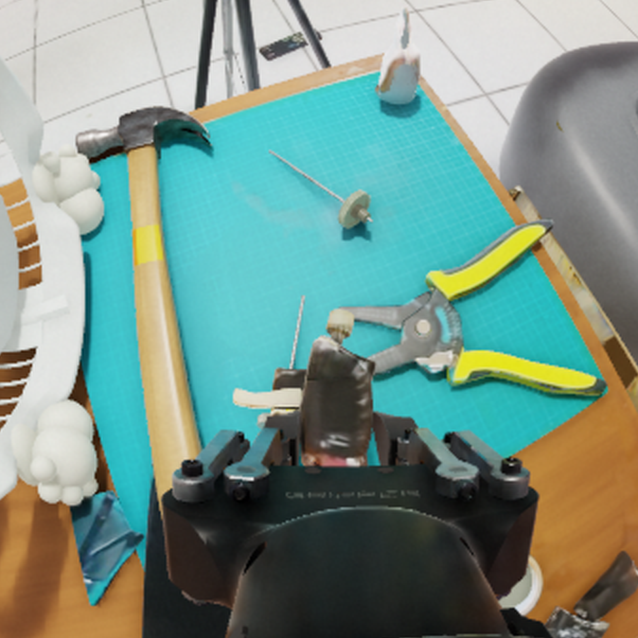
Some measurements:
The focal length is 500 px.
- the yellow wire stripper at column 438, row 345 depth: 11.5 in
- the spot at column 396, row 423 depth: 7.4 in
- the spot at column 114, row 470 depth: 10.7 in
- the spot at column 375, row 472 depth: 5.3 in
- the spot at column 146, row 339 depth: 10.8 in
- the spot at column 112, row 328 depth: 11.8 in
